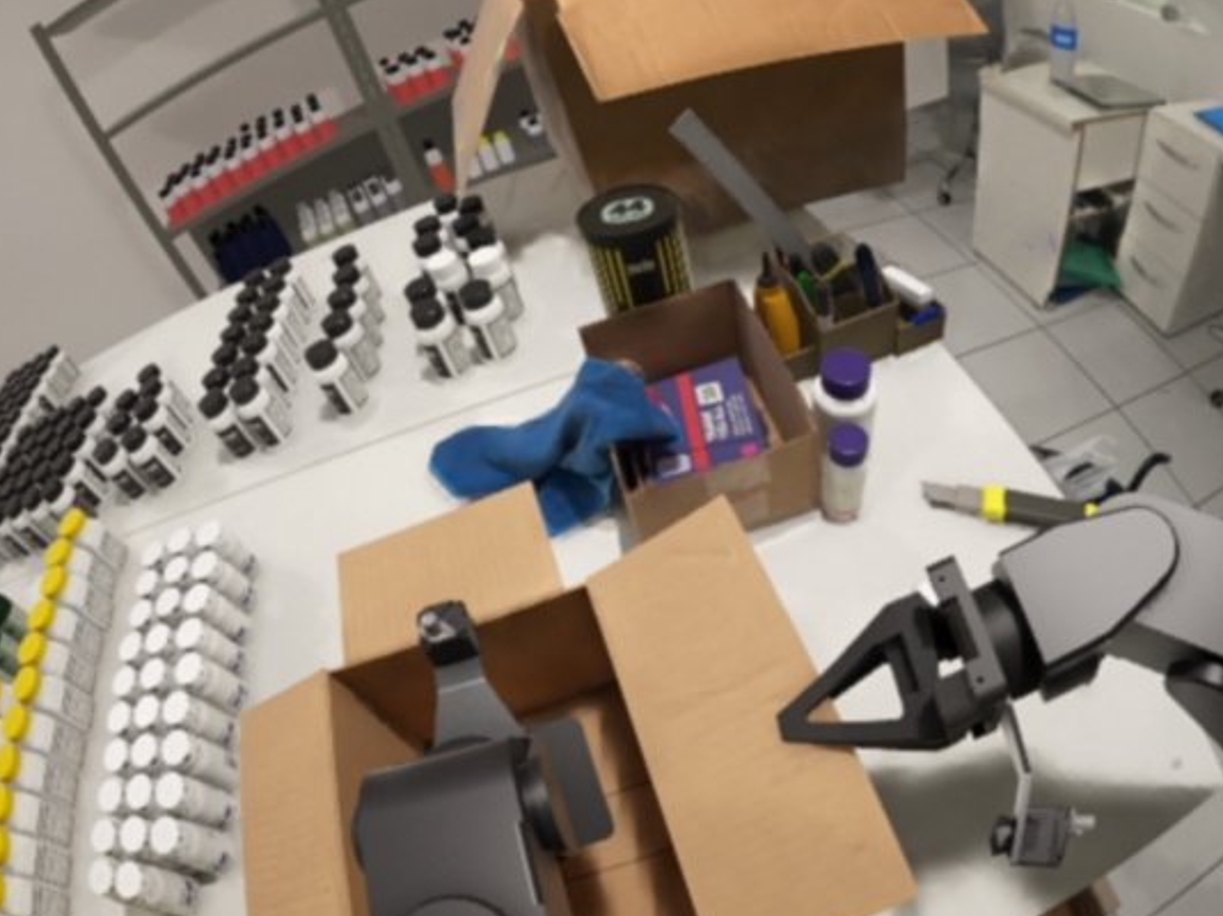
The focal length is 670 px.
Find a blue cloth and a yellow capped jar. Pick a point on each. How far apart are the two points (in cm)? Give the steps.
Blue cloth: pixel (619, 411), depth ≈ 55.6 cm
Yellow capped jar: pixel (46, 866), depth ≈ 46.1 cm
Offset in the image plane ≈ 73.6 cm
Depth offset = 55.6 - 46.1 = 9.5 cm
Total distance = √(offset in the image plane² + depth offset²) = √(73.6² + 9.5²) = 74.2 cm
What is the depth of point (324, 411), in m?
0.863
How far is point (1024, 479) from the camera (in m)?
0.490
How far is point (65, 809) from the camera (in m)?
0.541
